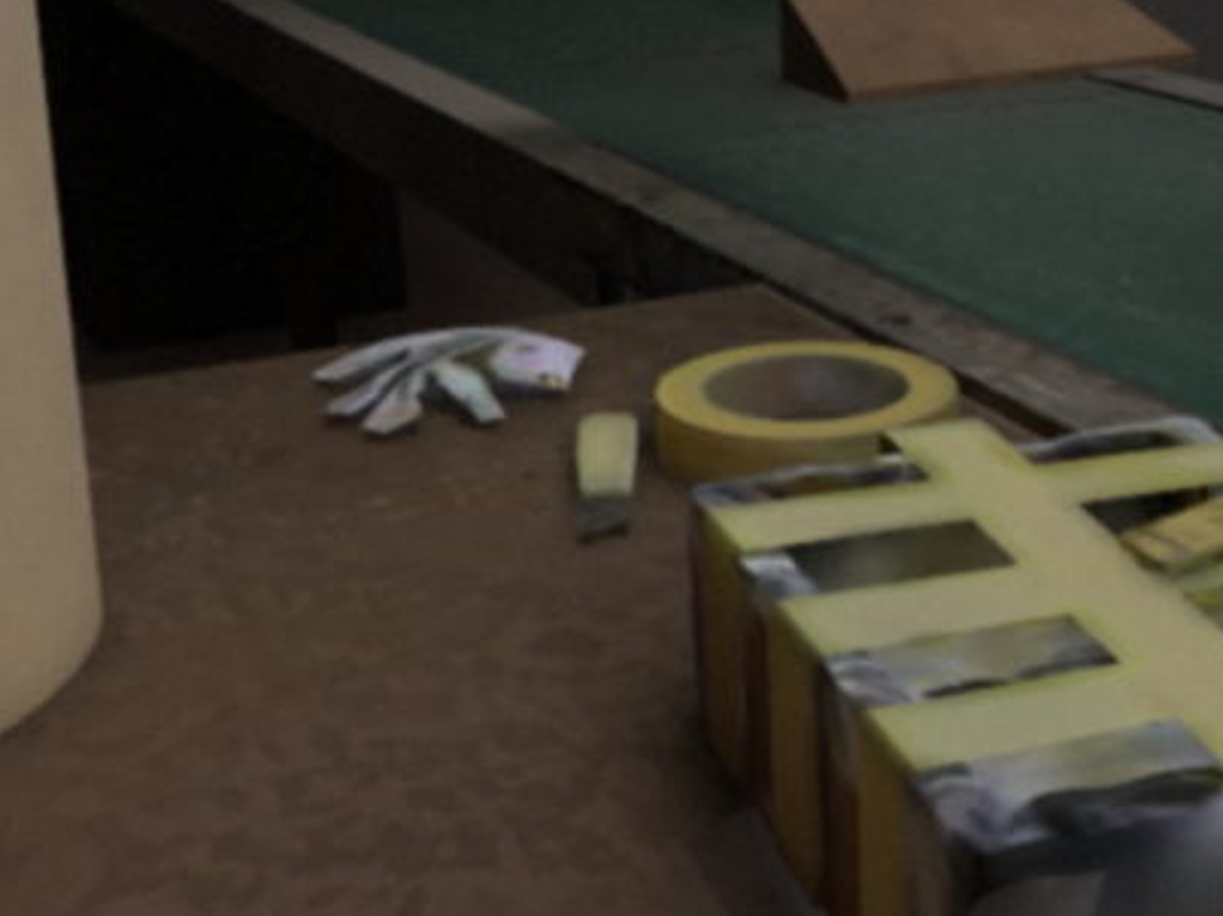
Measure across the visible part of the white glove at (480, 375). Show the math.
Actual size ≈ 9.5 cm
Endpoints: (343, 394), (579, 362)
Apparent size = √((579 - 343)² + (394 - 362)²) = 238 px
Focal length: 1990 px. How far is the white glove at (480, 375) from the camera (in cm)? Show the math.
Distance = focal length · actual size / apparent size = 1990 · 9.5 / 238 = 79.4 cm
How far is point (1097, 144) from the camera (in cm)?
123.5
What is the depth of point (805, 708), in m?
0.440
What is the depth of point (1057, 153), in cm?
121.1
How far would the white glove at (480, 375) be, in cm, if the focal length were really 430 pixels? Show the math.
Distance = focal length · actual size / apparent size = 430 · 9.5 / 238 = 17.2 cm
